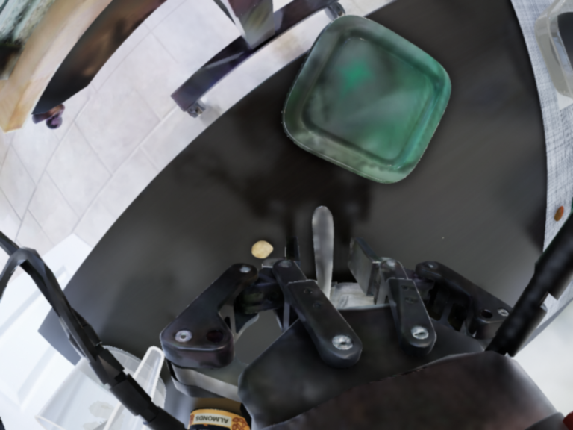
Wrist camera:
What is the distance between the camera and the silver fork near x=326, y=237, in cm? 17.1 centimetres
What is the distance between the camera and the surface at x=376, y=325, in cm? 8.3 centimetres
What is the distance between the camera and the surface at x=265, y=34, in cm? 58.7 centimetres
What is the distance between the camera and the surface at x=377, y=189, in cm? 16.8 centimetres
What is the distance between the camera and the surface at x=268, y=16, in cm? 47.5 centimetres
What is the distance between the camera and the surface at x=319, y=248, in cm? 17.2 centimetres
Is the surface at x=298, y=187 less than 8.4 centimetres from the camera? No
